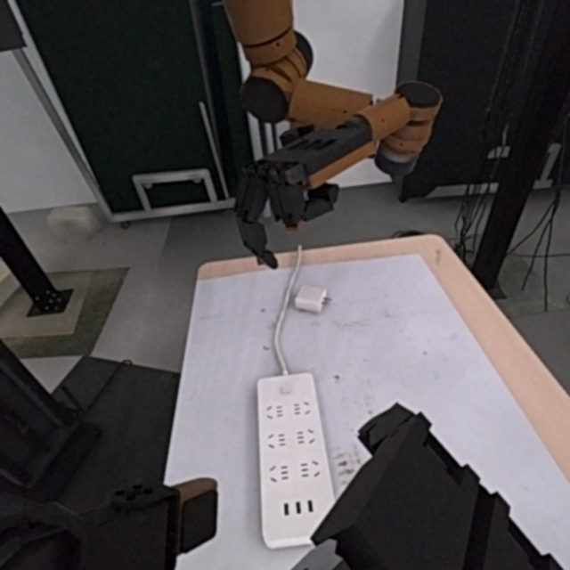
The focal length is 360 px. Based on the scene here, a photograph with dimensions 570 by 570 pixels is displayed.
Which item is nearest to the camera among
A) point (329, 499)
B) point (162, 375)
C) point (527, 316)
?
point (329, 499)

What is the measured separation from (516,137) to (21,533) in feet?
5.091

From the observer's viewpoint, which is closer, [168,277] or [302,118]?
[302,118]

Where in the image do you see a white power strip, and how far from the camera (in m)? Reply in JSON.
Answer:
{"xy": [288, 409], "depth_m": 0.510}

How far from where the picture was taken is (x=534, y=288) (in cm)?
161.8

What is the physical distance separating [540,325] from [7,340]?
2.334 metres

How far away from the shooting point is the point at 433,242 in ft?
2.822

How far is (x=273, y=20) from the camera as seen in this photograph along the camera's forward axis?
1.893 feet

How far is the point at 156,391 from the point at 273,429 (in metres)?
0.521

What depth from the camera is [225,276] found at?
0.830 meters

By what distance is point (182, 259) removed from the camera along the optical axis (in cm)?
204.2

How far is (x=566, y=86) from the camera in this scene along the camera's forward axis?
1089 millimetres

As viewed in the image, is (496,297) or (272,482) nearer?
(272,482)

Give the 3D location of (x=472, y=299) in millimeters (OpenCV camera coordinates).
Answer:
(369, 29, 705)

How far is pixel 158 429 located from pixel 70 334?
1.090 meters

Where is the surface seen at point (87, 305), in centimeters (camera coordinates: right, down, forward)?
(-99.3, 10.1, 180.2)

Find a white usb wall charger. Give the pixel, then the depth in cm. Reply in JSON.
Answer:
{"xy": [309, 301], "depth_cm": 68.0}

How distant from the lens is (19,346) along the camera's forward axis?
161.9 centimetres

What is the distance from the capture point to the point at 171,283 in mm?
1882
